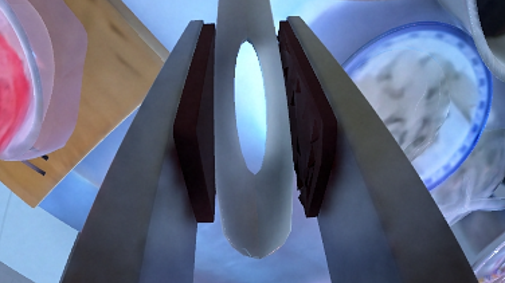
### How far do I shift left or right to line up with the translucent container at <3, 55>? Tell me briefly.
195 millimetres to the left.

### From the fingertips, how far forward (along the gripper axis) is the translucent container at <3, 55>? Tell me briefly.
109 millimetres forward.

